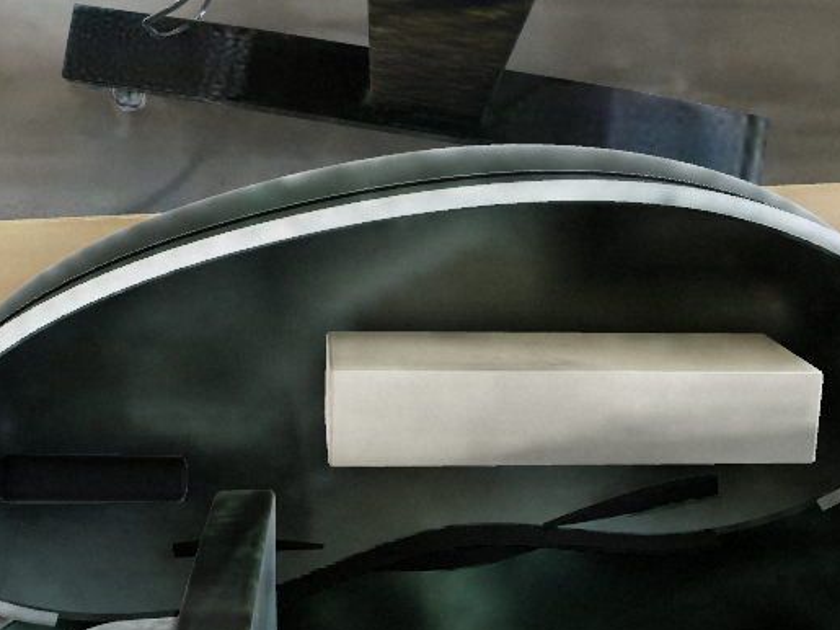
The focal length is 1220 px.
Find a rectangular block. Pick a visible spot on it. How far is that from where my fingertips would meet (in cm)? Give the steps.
Where the fingertips would meet: at (589, 509), depth ≈ 16.9 cm
Rectangular block: at (491, 407), depth ≈ 18.0 cm
Ahead = object depth - fingertip depth = 18.0 - 16.9 = 1.1 cm
Right of the fingertips ≈ -1.3 cm
Down from the fingertips ≈ -1.3 cm
Distance = √(ahead² + right² + down²) = √(1.1² + (-1.3)² + (-1.3)²) = 2.1 cm
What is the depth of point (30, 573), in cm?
19.6
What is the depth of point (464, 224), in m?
0.19
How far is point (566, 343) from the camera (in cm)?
19.7
